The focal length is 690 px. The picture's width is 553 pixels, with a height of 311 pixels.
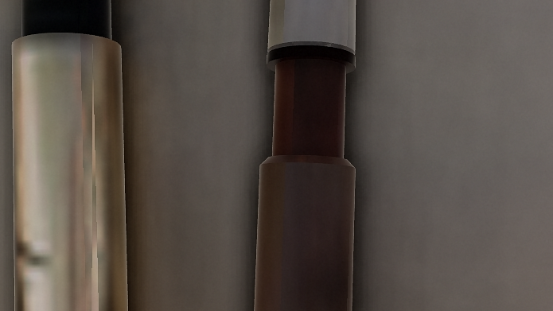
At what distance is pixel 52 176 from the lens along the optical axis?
0.10m

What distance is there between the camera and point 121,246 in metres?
0.10

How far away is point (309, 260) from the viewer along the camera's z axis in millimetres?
96

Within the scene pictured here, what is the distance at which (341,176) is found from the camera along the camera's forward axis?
99 millimetres

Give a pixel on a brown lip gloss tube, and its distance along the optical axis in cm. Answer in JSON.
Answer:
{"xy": [304, 95], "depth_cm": 10.0}

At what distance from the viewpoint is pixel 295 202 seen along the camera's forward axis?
97mm

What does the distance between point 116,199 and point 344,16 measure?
43 mm

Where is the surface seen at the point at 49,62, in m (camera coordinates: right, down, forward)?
(-0.032, -0.013, 0.099)

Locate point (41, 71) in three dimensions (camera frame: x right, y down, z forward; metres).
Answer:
(-0.033, -0.012, 0.099)

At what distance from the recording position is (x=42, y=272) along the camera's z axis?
96 millimetres

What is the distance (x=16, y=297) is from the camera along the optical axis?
3.89 inches

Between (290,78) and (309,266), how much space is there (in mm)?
27

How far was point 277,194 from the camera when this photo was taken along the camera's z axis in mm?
98
